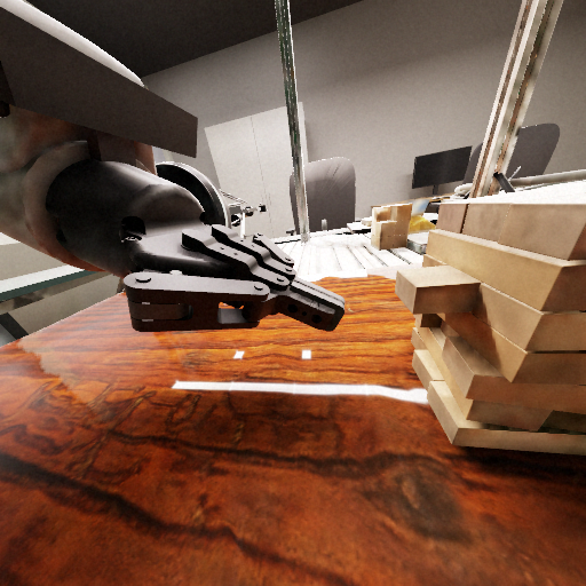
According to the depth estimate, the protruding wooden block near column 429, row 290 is 81mm from the camera.
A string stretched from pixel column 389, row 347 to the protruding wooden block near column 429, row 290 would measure 85mm.
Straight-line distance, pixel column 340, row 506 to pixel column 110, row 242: 165mm.
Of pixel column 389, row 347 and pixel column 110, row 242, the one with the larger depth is pixel column 389, row 347.
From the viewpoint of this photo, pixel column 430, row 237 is 112mm away.
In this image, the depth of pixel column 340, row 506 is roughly 75mm.
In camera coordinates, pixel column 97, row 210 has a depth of 92mm.
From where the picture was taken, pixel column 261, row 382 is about 136mm away.
